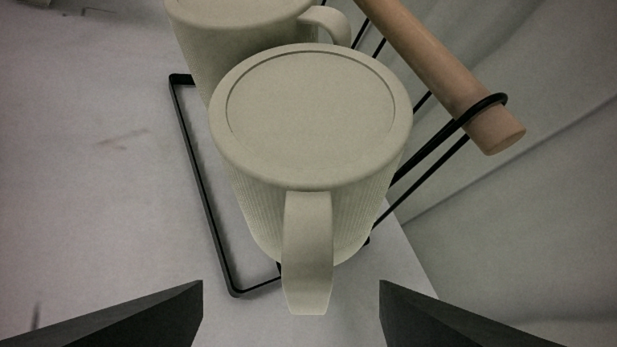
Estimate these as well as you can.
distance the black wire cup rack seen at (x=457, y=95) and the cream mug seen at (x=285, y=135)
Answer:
65 millimeters
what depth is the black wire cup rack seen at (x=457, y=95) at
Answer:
101 millimeters
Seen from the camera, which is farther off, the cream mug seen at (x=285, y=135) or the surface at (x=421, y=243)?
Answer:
The surface at (x=421, y=243)
